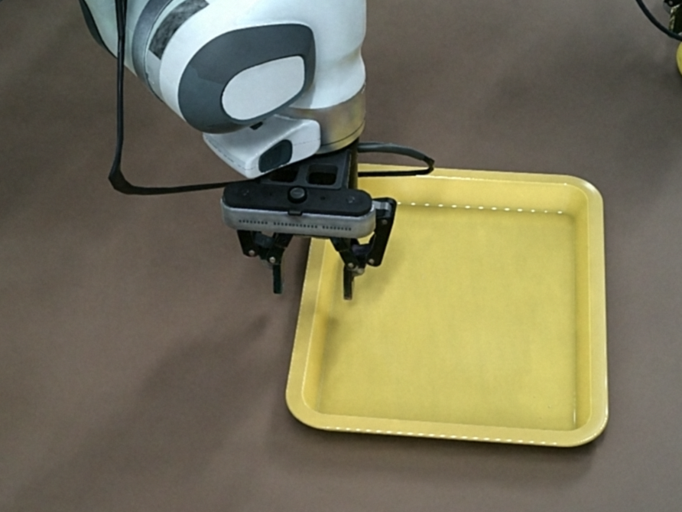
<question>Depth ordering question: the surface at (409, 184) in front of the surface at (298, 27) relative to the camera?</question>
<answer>Nope</answer>
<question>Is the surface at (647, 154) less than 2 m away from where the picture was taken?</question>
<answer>Yep</answer>
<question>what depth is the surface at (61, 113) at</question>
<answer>About 1.66 m.</answer>
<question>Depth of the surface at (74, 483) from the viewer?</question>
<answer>1.30 m, roughly.</answer>
